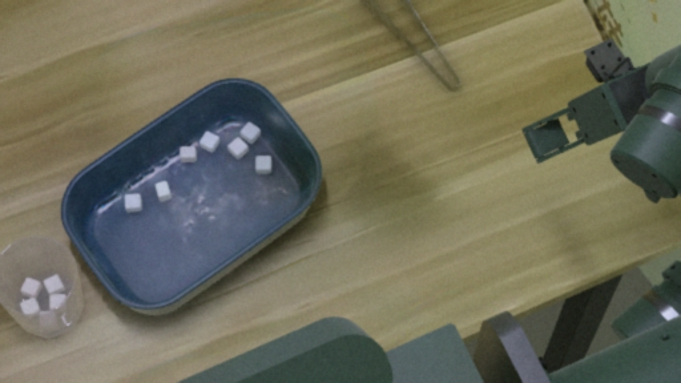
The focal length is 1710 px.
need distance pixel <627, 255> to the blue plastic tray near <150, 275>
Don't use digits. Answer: Forty-eight centimetres.
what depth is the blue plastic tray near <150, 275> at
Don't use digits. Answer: One hundred seventy centimetres.
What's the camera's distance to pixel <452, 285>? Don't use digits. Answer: One hundred seventy centimetres.
